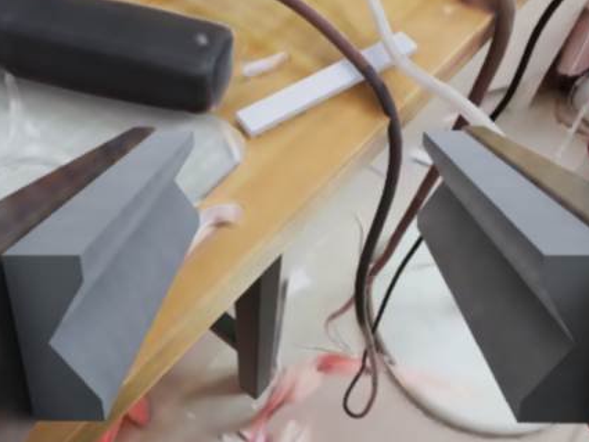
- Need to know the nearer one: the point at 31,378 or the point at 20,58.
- The point at 31,378
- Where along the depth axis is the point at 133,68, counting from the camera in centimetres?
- Around 16.2 cm
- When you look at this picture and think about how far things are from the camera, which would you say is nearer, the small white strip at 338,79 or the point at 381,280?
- The small white strip at 338,79
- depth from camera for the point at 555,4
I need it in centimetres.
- Around 29.2 cm
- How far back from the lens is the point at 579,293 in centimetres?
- Around 5.6 cm
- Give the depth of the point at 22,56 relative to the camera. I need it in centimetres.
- Around 16.7 cm
